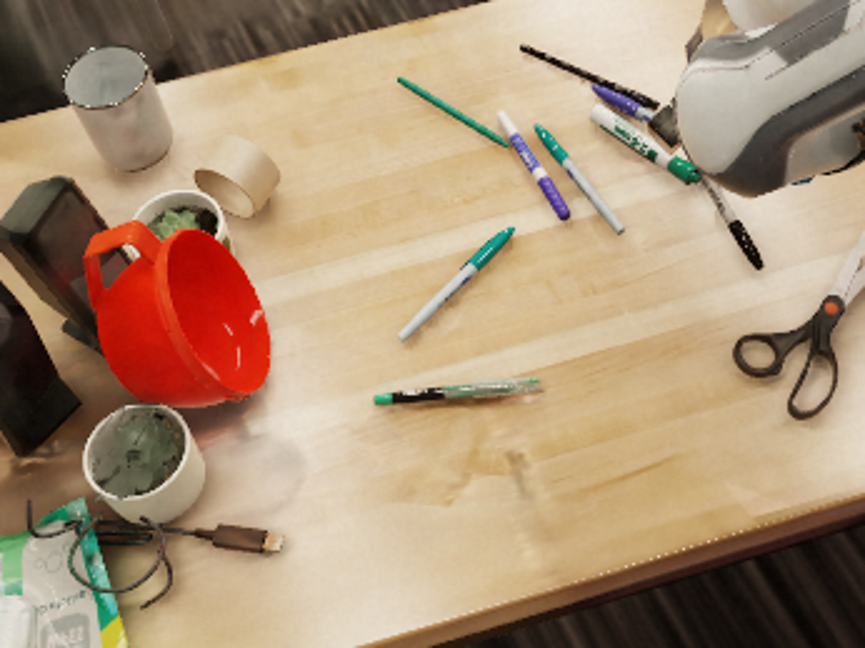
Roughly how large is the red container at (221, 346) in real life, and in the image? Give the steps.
Actual size ≈ 12.6 cm
Edge pixels: (161, 242), (201, 405)
Size in the image = √((201 - 161)² + (405 - 242)²) = 168 px
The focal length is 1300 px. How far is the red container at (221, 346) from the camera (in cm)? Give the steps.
Distance = focal length × actual size / size in the image = 1300 × 12.6 / 168 = 97.5 cm
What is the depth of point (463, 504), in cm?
98.7
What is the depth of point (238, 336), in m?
1.077
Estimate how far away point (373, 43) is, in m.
1.265
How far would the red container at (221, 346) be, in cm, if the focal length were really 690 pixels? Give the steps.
Distance = focal length × actual size / size in the image = 690 × 12.6 / 168 = 51.8 cm
